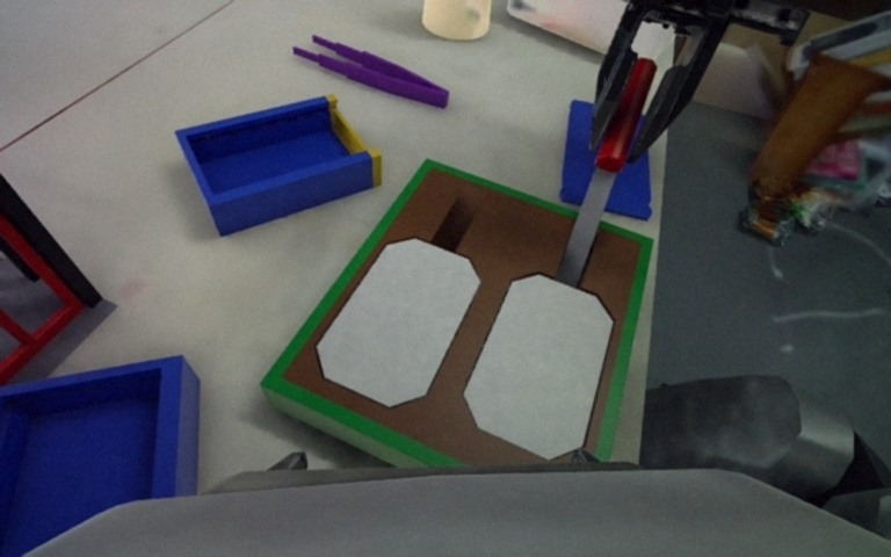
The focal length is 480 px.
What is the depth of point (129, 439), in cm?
19.4
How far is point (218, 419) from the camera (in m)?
0.20
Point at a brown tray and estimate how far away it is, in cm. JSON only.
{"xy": [448, 431], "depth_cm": 18.9}
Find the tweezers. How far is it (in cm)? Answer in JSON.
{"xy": [429, 92], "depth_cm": 35.4}
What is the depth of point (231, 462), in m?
0.20
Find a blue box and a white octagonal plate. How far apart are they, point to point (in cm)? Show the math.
Blue box: pixel (299, 139), depth ≈ 31.8 cm
White octagonal plate: pixel (527, 368), depth ≈ 21.0 cm
Offset in the image plane ≈ 18.7 cm
Depth offset = 31.8 − 21.0 = 10.8 cm
Total distance = √(offset in the image plane² + depth offset²) = √(18.7² + 10.8²) = 21.6 cm
